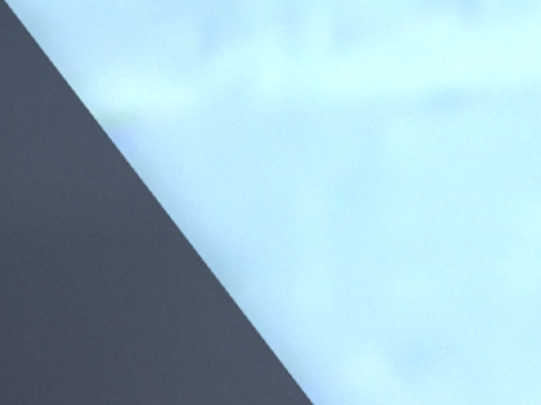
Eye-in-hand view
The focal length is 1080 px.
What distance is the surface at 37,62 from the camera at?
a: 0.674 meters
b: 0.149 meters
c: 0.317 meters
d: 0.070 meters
b
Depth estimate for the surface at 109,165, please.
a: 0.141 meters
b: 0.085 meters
a
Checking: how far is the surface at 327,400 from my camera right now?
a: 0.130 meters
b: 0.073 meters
a
